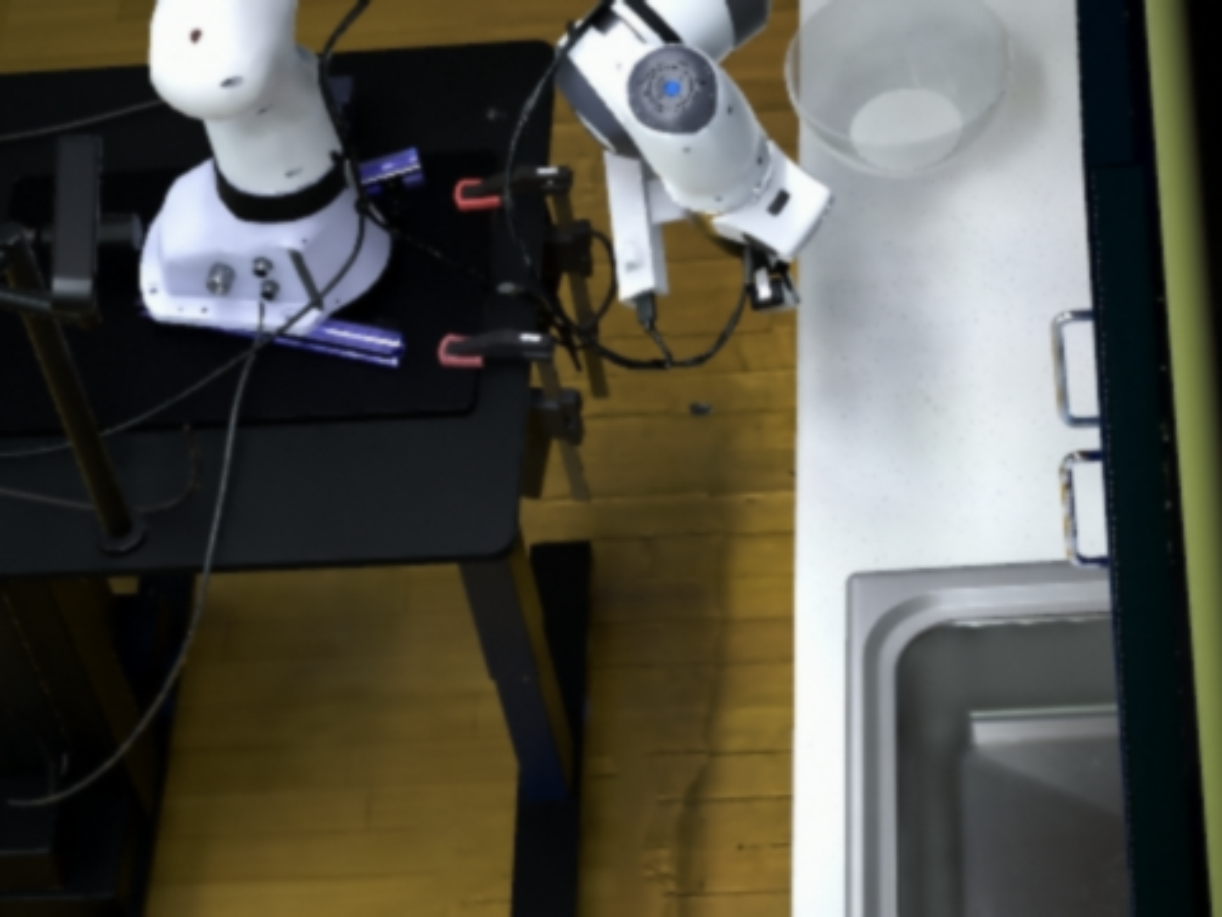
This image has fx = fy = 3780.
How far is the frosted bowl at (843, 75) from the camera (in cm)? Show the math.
True span ≈ 20.0 cm
Edges: (787, 89), (1010, 89)
Span in the image = 1010 − 787 = 223 px
Distance = focal length × true span ÷ span in the image = 3780 × 20.0 ÷ 223 = 339.0 cm
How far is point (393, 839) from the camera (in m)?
4.012
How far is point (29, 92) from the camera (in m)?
3.592
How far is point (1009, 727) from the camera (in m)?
3.079
